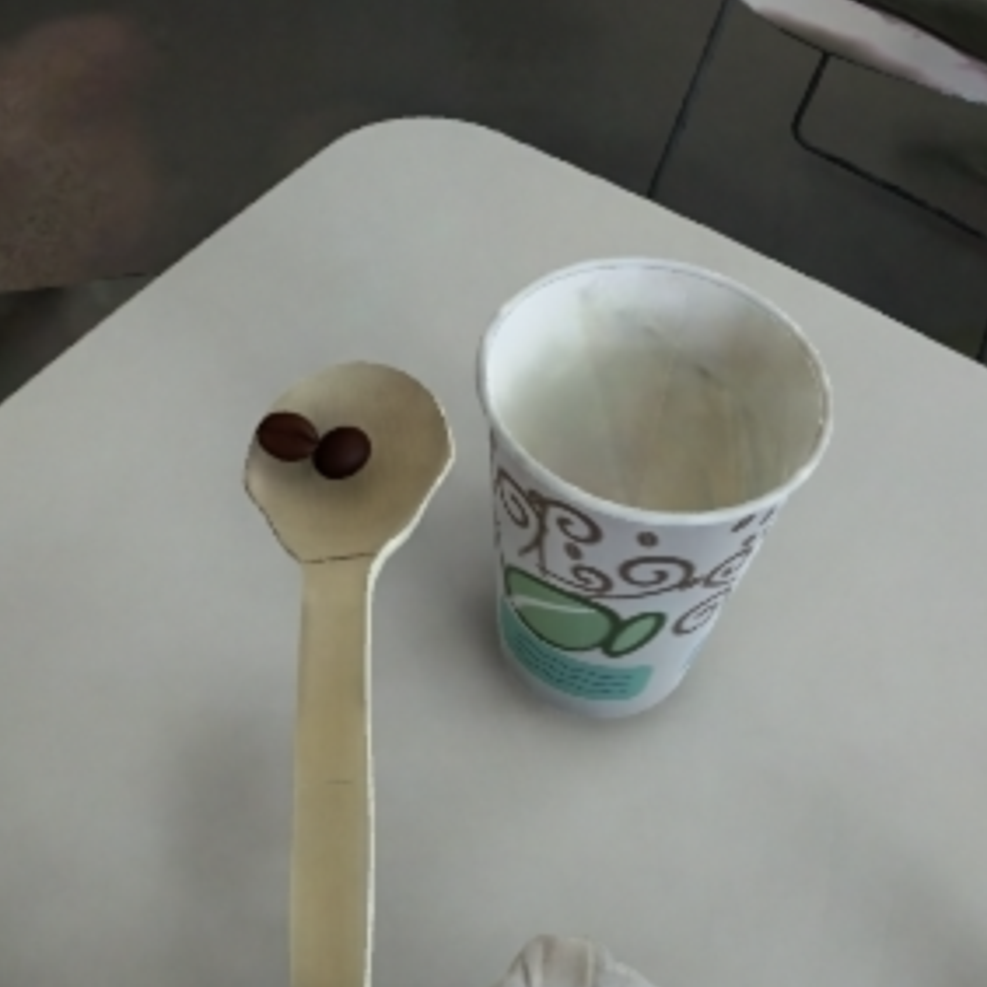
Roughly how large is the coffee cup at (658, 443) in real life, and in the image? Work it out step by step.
Real size ≈ 12.0 cm
Edge pixels: (641, 256), (680, 678)
Size in the image = sqrt((680 - 641)^2 + (678 - 256)^2) = 424 px
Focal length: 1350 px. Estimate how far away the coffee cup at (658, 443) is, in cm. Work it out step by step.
Distance = focal length * real size / size in the image = 1350 * 12.0 / 424 = 38.2 cm
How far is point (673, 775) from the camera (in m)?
0.38
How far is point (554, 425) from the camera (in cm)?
38.3
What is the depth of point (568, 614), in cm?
34.5
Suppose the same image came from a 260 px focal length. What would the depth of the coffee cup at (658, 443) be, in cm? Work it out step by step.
Distance = focal length * real size / size in the image = 260 * 12.0 / 424 = 7.4 cm
